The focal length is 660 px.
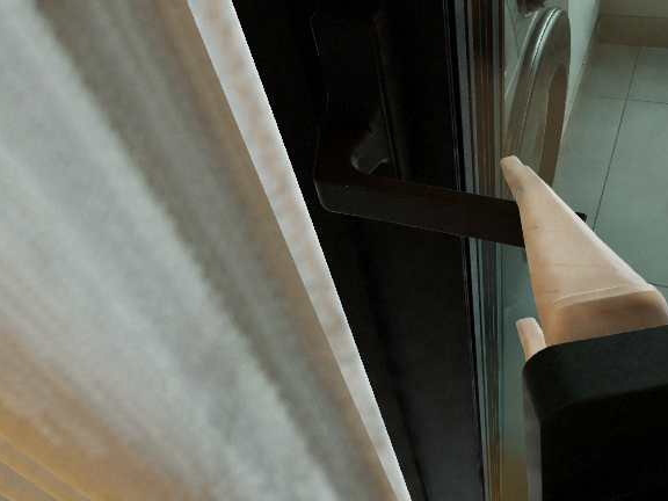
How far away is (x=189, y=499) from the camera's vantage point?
0.652 ft

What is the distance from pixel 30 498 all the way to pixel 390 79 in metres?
0.267

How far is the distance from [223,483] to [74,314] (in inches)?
3.61

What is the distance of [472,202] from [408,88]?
0.260 feet

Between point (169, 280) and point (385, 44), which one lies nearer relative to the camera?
point (169, 280)

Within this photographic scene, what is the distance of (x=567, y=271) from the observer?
0.156 meters

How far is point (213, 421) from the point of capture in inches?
7.49

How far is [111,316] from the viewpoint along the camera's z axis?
0.145 meters

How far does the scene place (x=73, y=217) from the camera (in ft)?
0.423

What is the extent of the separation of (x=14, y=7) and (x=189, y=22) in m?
0.040

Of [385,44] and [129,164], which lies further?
[385,44]

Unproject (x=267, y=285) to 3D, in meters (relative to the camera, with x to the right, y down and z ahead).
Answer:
(-0.022, 0.012, 0.216)

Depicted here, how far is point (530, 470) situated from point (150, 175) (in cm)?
11.3

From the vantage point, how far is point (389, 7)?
0.894ft

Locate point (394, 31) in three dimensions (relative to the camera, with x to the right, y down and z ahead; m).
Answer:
(0.026, -0.094, 0.283)

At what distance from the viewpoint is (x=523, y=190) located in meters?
0.195

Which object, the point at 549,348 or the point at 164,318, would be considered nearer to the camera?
the point at 549,348

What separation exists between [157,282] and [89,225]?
0.089 ft

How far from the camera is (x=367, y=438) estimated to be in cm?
31.3

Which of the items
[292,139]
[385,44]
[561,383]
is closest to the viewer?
[561,383]

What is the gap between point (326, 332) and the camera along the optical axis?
0.637 ft

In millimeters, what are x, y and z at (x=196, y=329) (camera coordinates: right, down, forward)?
(-37, 21, 175)

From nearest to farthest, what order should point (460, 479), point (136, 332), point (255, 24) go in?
point (136, 332) < point (255, 24) < point (460, 479)
